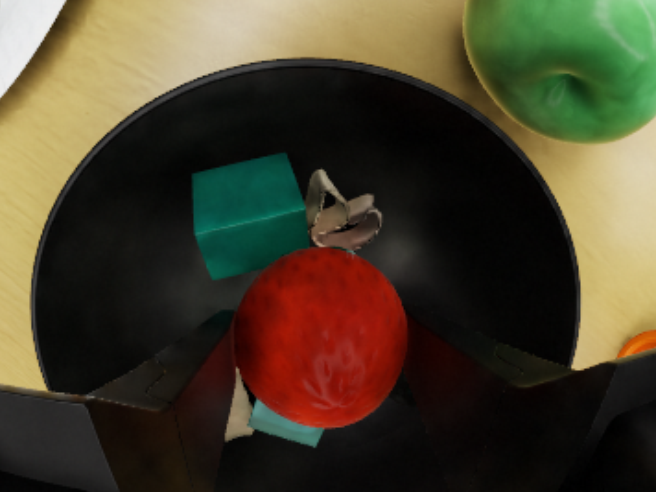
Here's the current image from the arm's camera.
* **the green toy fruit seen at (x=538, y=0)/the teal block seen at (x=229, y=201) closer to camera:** The green toy fruit.
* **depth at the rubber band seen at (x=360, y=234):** 6.2 in.
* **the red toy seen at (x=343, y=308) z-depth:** 3.5 in.
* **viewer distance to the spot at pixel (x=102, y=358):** 5.4 in.
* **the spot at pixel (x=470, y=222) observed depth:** 5.6 in.
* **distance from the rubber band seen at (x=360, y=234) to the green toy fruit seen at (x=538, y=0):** 4.0 in.
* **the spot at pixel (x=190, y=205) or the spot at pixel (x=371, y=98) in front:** The spot at pixel (x=371, y=98).
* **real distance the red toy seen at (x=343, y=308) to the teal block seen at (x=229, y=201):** 2.2 in.
